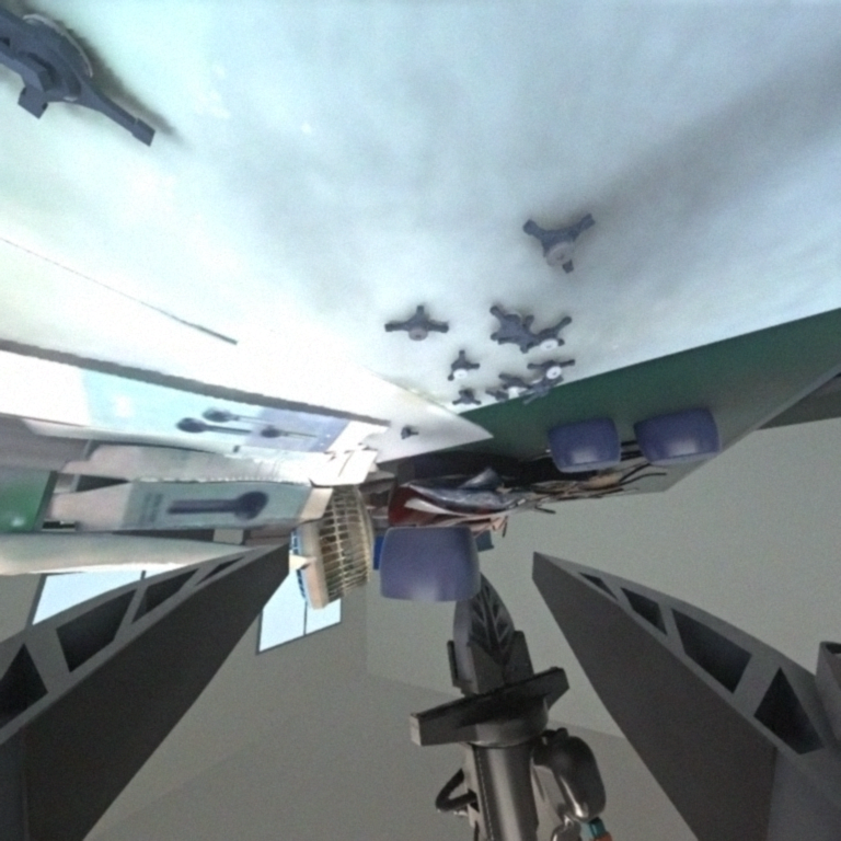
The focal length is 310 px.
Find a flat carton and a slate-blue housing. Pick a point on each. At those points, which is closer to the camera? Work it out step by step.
Flat carton: pixel (42, 394), depth: about 20.1 cm
Slate-blue housing: pixel (403, 576), depth: about 24.8 cm
Depths: 20.1 < 24.8
Closer: flat carton
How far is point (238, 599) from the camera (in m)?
0.083
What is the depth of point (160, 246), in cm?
12.7
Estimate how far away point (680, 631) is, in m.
0.068
